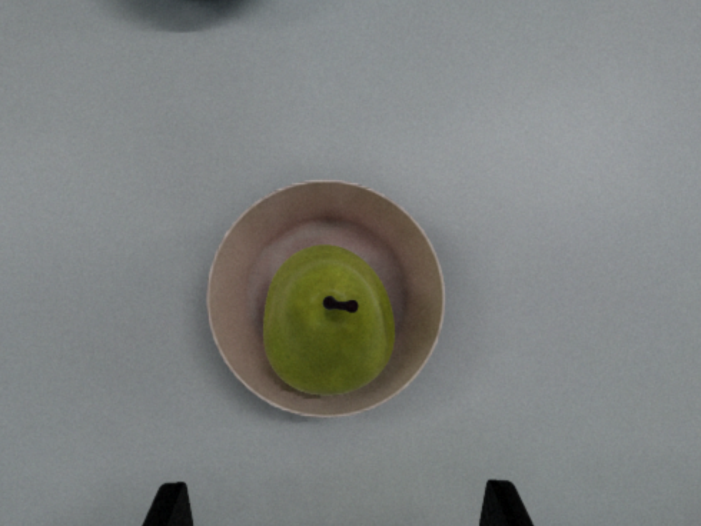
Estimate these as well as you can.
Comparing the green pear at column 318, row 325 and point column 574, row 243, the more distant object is point column 574, row 243.
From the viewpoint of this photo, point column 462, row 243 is 27.3 cm away.
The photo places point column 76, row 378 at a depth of 25.8 cm.
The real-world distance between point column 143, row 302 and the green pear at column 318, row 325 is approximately 14.0 cm.
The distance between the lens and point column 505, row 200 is 27.5 cm.
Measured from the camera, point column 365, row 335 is 18.6 cm away.
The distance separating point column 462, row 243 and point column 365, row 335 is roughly 11.4 cm.
